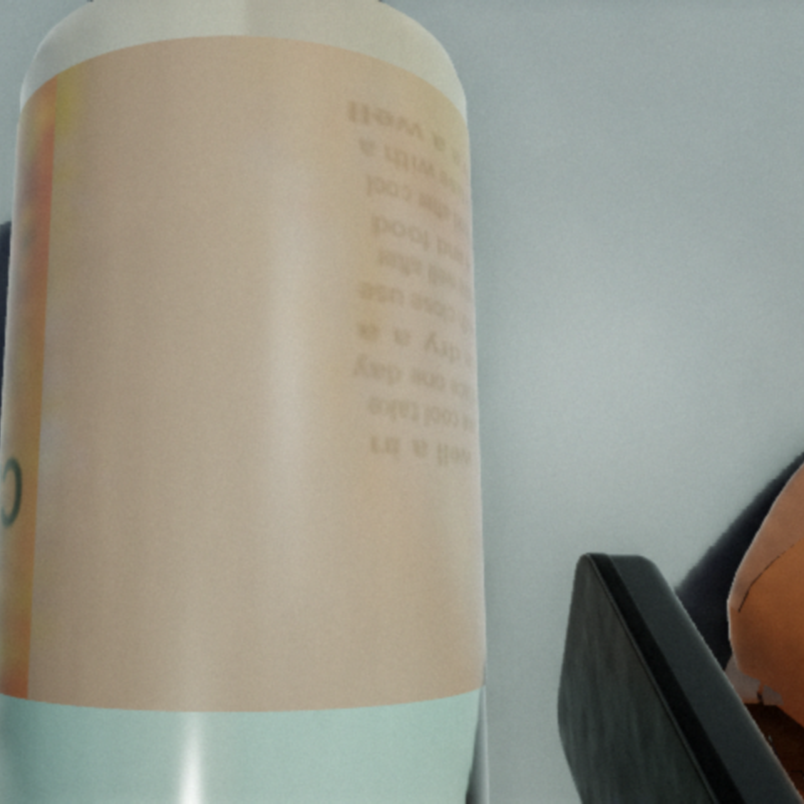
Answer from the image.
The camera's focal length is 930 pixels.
With respect to the gripper tips, the lateral displacement of point 670,332 is 6 centimeters right.
Point 396,134 lies roughly 5 centimeters from the fingertips.
The left/right displacement of point 762,464 relative to the tool tip is 7 centimeters right.
The approach-axis offset between the TCP and point 762,464 is 4 centimeters.
